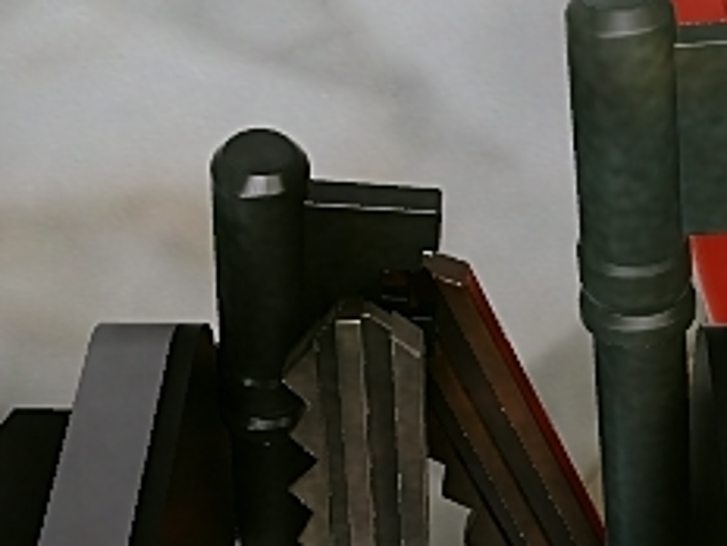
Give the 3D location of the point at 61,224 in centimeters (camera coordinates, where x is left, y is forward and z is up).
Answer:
(16.6, 98.0, 2.7)

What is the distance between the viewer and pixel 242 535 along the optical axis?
12.3cm

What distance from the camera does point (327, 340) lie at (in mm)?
104

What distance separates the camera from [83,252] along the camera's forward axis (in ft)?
3.26

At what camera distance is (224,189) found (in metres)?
0.10

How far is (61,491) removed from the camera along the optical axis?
0.333ft

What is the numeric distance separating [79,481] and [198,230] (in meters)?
0.88

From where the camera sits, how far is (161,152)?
939 mm

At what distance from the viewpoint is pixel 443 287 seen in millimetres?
107

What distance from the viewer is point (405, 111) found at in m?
0.91

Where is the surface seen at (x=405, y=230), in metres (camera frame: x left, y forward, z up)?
(-0.003, 0.102, 0.002)

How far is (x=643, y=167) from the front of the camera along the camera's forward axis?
0.09m

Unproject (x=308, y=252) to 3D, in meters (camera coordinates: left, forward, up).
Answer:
(0.003, 0.104, 0.001)
